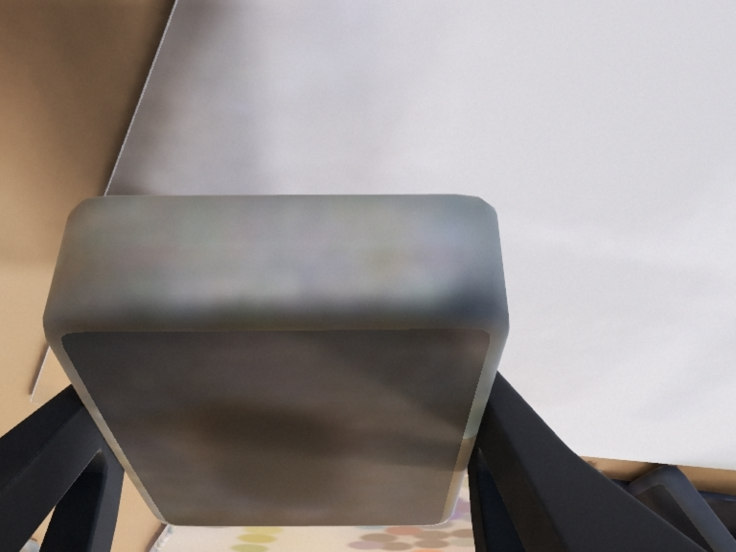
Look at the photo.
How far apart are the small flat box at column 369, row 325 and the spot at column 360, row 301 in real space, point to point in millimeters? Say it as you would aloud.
three millimetres
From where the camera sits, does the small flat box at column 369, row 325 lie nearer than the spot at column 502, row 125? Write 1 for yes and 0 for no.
1
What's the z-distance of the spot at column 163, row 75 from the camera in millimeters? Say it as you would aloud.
one hundred thirty-three millimetres
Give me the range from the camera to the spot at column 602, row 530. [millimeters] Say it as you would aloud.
eighty-six millimetres
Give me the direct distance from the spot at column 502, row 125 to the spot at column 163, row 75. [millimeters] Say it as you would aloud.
fifty-eight millimetres
